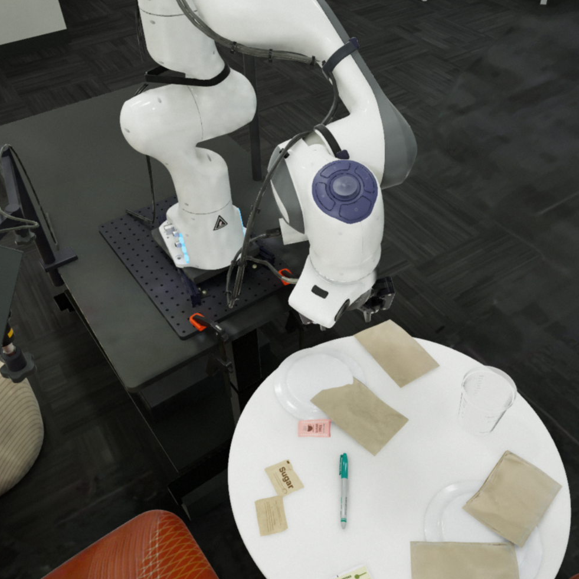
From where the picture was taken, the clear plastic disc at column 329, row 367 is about 4 ft away.
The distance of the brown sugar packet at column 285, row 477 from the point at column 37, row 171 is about 4 ft.
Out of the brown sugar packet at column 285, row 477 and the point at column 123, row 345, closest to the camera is the brown sugar packet at column 285, row 477.
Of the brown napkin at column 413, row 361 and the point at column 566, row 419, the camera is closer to the brown napkin at column 413, row 361.
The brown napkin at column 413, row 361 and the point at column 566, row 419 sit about 3 ft from each other.
